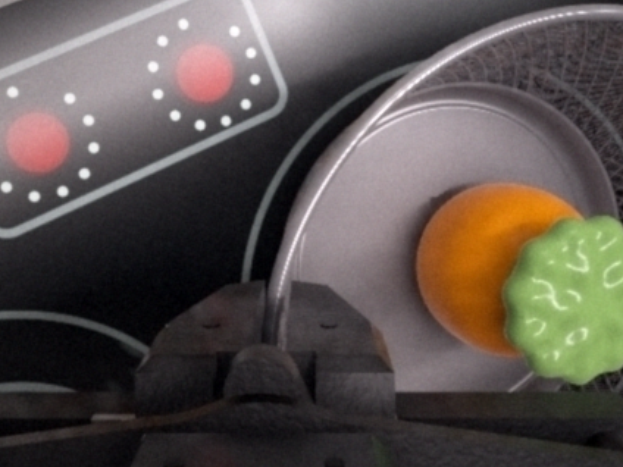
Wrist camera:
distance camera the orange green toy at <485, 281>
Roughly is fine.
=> 18 centimeters
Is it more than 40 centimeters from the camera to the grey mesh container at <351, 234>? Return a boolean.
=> false
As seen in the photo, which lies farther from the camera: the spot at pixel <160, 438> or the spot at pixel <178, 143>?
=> the spot at pixel <178, 143>
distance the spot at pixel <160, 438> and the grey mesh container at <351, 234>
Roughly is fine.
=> 12 centimeters
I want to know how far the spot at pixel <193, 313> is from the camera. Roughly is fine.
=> 13 centimeters
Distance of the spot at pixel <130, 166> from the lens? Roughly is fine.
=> 19 centimeters
